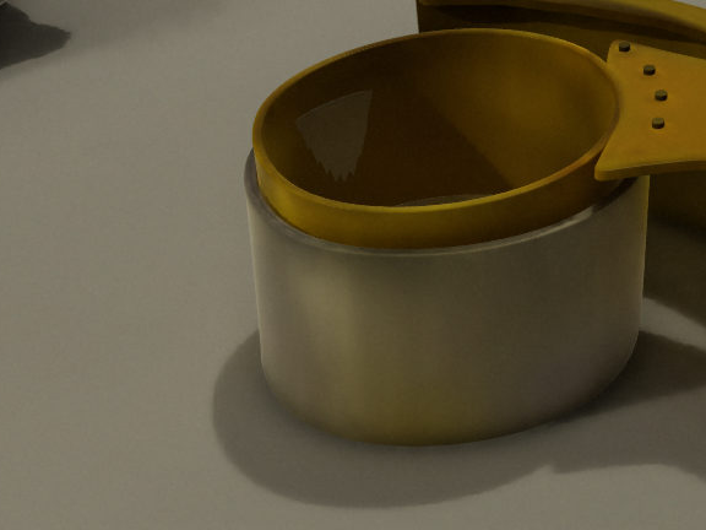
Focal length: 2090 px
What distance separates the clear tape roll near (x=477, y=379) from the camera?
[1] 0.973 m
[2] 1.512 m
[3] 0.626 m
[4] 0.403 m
[4] 0.403 m

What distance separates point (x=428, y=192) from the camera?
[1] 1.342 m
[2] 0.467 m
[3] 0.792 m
[2] 0.467 m

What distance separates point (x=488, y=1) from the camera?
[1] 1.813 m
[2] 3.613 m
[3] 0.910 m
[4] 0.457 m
[4] 0.457 m

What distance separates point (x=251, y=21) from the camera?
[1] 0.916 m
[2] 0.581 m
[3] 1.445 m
[2] 0.581 m

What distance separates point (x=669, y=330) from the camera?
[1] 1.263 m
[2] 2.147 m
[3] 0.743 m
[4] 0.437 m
[4] 0.437 m

